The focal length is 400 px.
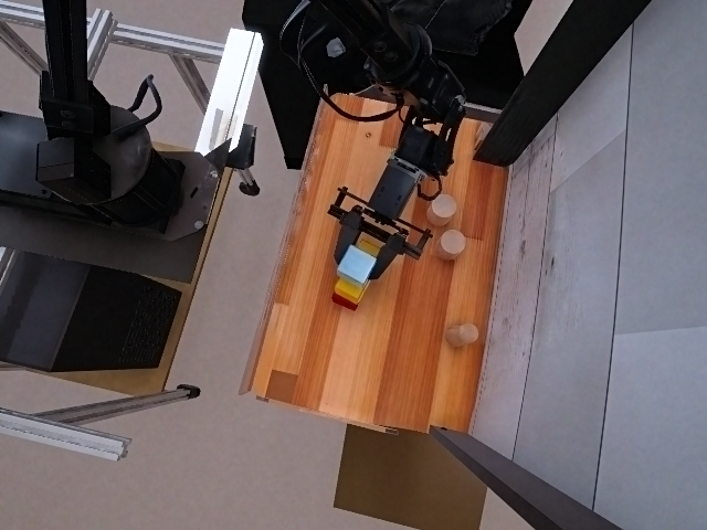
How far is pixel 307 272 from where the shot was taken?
0.47 metres

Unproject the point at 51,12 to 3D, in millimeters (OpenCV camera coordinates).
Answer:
(-172, -144, 228)

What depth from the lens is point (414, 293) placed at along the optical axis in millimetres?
471

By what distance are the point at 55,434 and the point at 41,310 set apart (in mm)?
172

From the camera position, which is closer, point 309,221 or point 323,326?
point 323,326

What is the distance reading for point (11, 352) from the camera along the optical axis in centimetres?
51.3

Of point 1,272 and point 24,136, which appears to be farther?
point 1,272

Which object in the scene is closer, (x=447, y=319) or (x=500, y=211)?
(x=447, y=319)

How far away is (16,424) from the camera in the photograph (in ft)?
1.46

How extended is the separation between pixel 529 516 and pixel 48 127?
0.42 m

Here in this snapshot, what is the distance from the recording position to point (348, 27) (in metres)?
0.26

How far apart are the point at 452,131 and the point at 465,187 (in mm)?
153

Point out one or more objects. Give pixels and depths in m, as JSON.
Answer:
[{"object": "blue cube", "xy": [356, 264], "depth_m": 0.378}, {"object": "wooden pin", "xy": [461, 332], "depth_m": 0.405}, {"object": "wooden cylinder", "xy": [453, 245], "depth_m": 0.453}]

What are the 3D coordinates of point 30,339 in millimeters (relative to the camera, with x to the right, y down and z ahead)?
(-418, 97, 517)

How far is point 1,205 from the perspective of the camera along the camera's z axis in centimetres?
44.9

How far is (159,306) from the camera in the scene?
0.75 metres

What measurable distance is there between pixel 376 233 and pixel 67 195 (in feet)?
0.89

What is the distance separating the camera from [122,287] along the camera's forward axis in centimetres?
62.0
